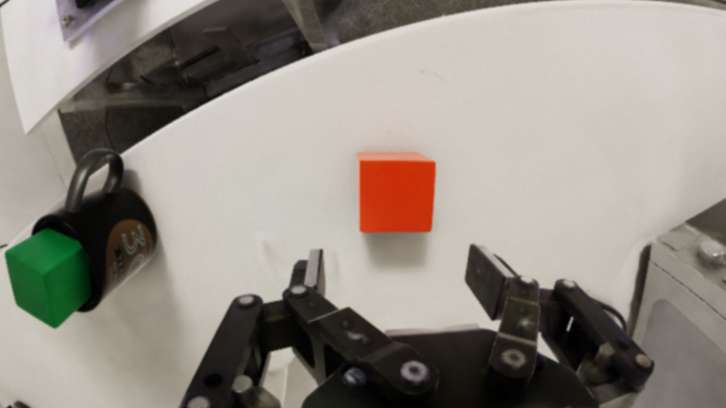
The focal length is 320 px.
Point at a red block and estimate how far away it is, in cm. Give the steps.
Location: (409, 187)
Edges: (356, 192), (434, 192)
Size in pixels = 434 − 356 = 78 px
True size ≈ 5.1 cm
Distance = focal length × true size / size in pixels = 320 × 5.1 / 78 = 20.9 cm
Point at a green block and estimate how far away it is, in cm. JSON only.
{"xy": [41, 278], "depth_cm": 15.4}
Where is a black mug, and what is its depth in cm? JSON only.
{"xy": [109, 232], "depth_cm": 21.6}
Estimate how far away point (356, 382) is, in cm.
7.1
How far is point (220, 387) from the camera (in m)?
0.073
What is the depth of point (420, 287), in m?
0.287
